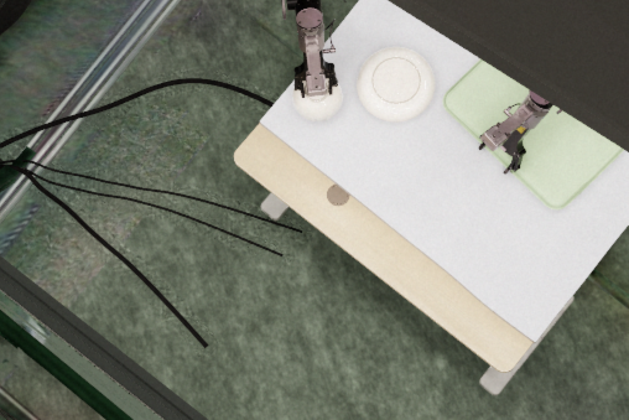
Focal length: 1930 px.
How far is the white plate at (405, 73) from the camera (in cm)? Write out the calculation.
True size ≈ 17.7 cm
Edges: (368, 111), (423, 57)
Size in pixels = √((423 − 368)² + (111 − 57)²) = 77 px
Depth = focal length × true size ÷ size in pixels = 1930 × 17.7 ÷ 77 = 443.6 cm
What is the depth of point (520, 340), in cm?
424.6
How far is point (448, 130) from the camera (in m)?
4.366
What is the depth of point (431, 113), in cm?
437.9
